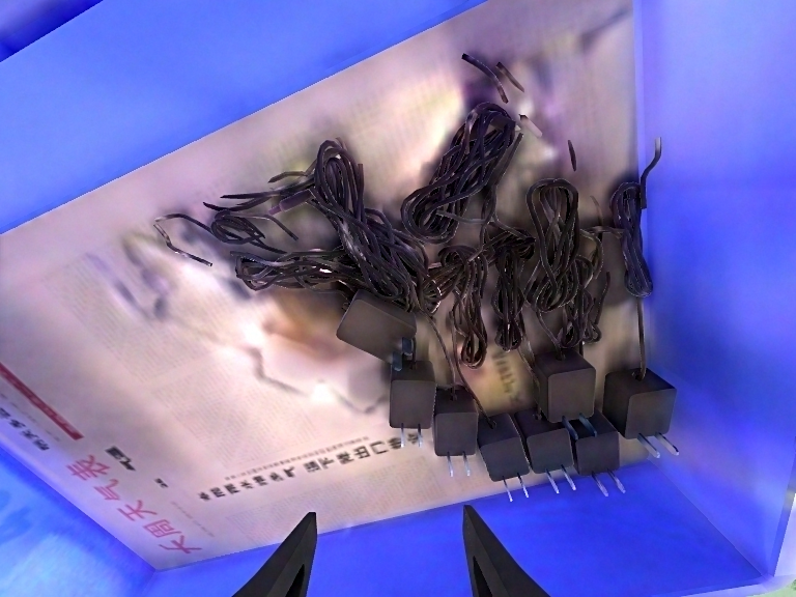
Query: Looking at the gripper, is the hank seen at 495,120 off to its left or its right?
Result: right
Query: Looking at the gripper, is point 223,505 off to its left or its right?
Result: left
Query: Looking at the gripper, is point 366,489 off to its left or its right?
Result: left
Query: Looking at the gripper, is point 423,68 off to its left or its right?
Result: right
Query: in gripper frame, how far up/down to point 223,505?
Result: The gripper's vertical error to point 223,505, expressed in its own frame, is 156 mm down.
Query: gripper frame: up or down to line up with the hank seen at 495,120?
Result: Move the gripper up.
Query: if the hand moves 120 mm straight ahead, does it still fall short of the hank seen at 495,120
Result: no
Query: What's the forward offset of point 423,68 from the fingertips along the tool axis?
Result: 70 mm from the fingertips.
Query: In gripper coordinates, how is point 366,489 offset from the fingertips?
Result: The fingertips will meet point 366,489 after a gripper-frame move of 29 mm to the left, 130 mm down and 145 mm forward.
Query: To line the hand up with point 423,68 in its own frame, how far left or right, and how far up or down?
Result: It's 17 mm to the right and 207 mm up in the gripper's frame.
